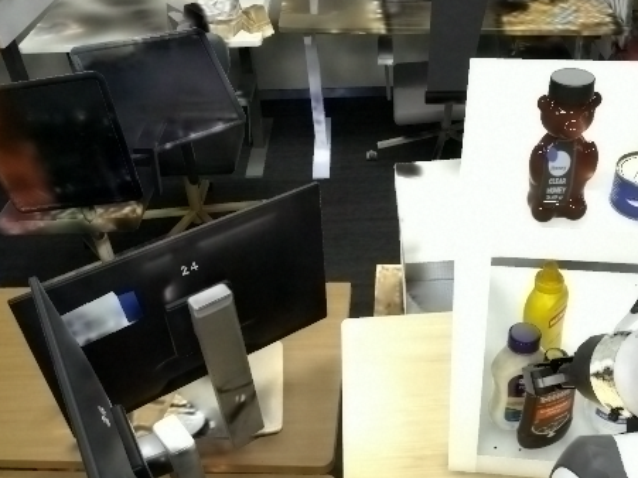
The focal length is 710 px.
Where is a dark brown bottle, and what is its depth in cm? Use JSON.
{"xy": [555, 191], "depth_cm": 67.2}
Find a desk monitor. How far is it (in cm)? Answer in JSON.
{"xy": [113, 477], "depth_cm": 77.6}
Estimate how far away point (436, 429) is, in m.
1.01
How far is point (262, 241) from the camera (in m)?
1.23
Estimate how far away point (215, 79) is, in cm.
243.8
